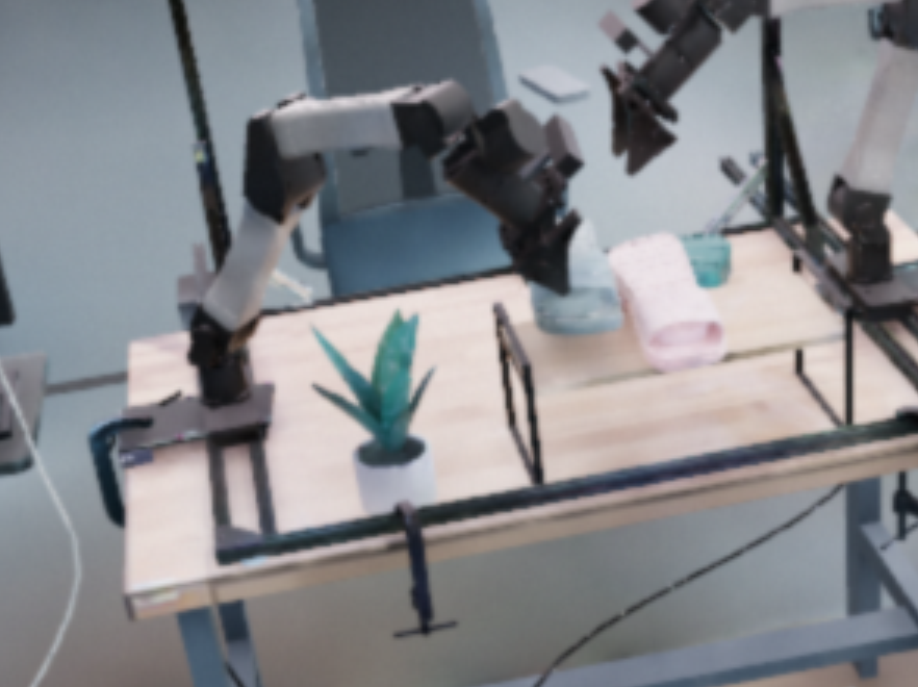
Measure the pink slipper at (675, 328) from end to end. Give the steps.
True size ≈ 9.8 cm
Opposite edges: (640, 341), (717, 315)
Size in pixels = √((717 - 640)² + (341 - 315)²) = 81 px
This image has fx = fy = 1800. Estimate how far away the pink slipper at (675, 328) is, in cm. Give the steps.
Distance = focal length · true size / size in pixels = 1800 · 9.8 / 81 = 217.8 cm
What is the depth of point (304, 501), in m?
2.270
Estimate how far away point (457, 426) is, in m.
2.399
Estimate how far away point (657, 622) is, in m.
3.461
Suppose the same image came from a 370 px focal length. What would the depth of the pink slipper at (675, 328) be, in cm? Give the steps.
Distance = focal length · true size / size in pixels = 370 · 9.8 / 81 = 44.8 cm
